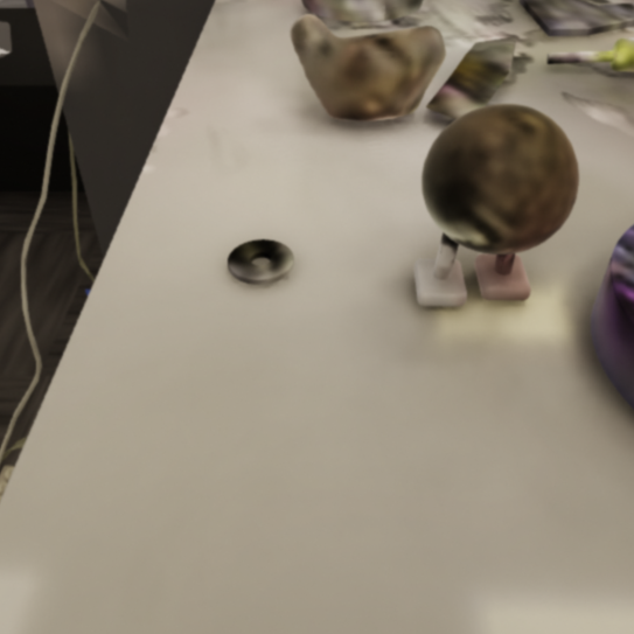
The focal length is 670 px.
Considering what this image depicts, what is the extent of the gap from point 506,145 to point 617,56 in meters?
0.240

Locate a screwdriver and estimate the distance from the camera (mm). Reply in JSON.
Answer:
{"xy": [626, 55], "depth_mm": 379}

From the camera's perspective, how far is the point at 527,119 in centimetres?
20.0

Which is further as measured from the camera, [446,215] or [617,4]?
[617,4]

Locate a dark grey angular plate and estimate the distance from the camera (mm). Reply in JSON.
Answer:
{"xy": [538, 5], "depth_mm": 465}

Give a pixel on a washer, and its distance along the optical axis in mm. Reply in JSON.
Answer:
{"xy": [243, 251], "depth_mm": 262}

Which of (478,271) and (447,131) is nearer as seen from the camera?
(447,131)

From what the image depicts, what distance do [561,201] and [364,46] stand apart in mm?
160

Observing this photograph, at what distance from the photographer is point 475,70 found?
38.0 cm

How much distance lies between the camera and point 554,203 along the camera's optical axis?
0.660 feet

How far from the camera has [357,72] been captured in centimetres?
32.2

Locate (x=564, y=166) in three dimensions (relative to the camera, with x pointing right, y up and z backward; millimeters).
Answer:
(74, 45, -200)

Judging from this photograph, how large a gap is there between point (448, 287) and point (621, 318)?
58mm

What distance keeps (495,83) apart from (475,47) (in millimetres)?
62

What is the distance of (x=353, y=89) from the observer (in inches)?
12.82

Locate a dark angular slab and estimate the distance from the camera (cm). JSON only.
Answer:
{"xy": [471, 91], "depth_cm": 35.9}

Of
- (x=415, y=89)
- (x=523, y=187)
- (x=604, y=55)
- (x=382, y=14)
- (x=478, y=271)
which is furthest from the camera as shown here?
(x=382, y=14)

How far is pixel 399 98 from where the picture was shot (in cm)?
33.0

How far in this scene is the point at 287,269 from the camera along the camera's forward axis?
9.97 inches

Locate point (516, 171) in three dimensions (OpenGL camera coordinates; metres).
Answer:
(0.058, 0.043, -0.195)

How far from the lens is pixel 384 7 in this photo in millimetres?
450
